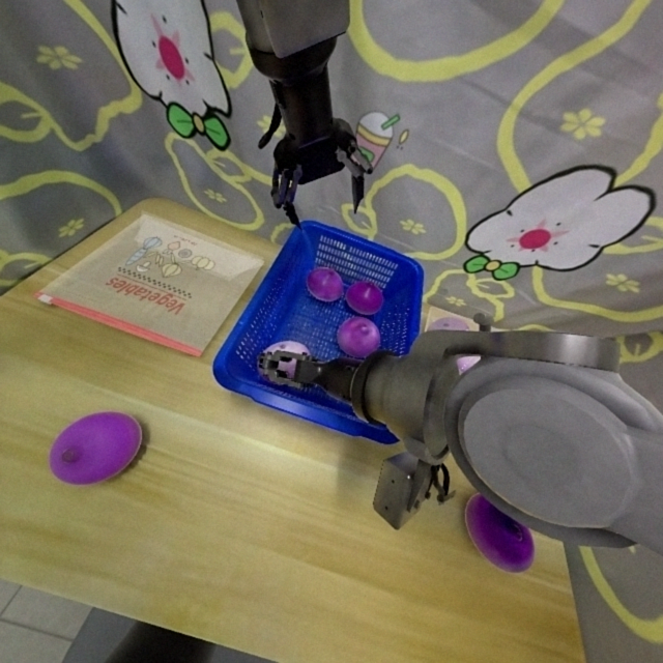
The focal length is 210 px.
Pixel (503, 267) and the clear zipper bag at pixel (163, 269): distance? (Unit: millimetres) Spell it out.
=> six hundred sixty millimetres
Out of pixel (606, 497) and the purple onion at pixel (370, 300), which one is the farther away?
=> the purple onion at pixel (370, 300)
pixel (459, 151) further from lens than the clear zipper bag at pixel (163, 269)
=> no
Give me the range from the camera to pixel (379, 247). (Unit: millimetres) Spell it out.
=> four hundred eighteen millimetres
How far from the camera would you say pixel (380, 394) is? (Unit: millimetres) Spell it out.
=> one hundred seventy millimetres
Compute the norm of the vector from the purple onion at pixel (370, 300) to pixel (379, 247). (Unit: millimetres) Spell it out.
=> one hundred eleven millimetres
